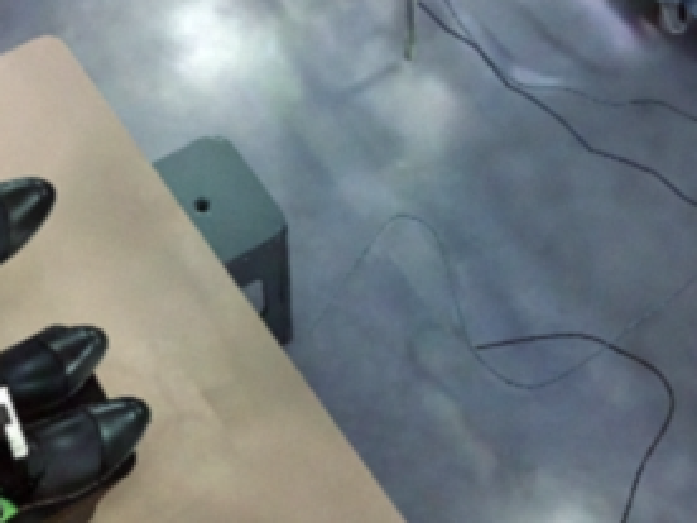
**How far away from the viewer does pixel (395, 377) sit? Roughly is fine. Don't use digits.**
two hundred ninety centimetres

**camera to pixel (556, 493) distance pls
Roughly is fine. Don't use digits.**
two hundred eighty-five centimetres

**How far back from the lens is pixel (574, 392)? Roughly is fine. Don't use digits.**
two hundred ninety-six centimetres

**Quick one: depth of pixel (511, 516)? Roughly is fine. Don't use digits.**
two hundred eighty-one centimetres

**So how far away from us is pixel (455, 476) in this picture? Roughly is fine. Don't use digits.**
two hundred eighty-three centimetres

